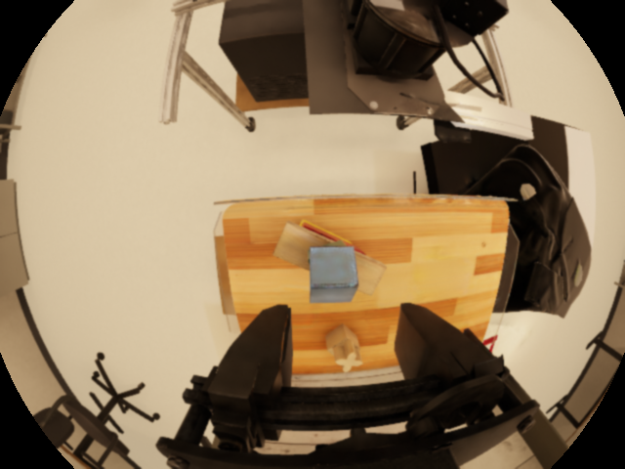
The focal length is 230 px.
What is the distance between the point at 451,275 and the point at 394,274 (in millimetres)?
88

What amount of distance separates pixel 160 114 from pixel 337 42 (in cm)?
24.2

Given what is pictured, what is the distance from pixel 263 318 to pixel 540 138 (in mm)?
571

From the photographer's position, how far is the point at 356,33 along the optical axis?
15.9 centimetres

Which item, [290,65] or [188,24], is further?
[290,65]

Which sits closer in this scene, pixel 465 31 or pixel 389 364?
pixel 465 31

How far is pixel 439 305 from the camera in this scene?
0.274m

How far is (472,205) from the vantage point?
0.248m

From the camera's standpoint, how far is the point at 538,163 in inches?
10.18

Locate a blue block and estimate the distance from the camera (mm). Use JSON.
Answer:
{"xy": [338, 276], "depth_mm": 135}

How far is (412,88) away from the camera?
20.2 centimetres

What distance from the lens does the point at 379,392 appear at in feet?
0.166

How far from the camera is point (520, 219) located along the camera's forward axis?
0.326 metres

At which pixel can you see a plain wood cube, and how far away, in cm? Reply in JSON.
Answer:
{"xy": [335, 338], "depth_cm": 25.8}

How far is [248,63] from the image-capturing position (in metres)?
0.338

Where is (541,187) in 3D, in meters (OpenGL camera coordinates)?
(0.415, 0.086, -0.262)

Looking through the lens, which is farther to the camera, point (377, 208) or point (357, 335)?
point (357, 335)

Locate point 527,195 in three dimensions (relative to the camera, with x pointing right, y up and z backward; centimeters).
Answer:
(39.5, 7.1, -28.6)

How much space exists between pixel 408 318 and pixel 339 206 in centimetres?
18.1
